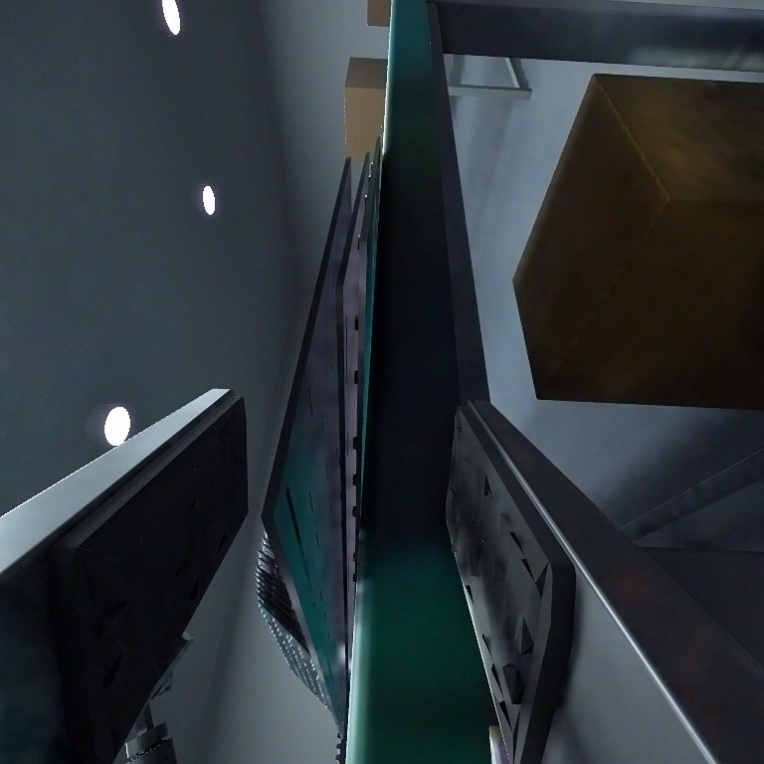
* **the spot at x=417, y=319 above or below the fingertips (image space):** above
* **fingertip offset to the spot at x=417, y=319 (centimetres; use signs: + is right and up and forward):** [+1.7, +2.0, +5.3]
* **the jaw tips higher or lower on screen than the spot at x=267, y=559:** higher
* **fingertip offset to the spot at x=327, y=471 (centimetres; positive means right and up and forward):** [-0.8, -1.7, +3.0]
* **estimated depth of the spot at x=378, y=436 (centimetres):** 10.3
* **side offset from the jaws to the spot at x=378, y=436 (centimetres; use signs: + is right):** +0.5
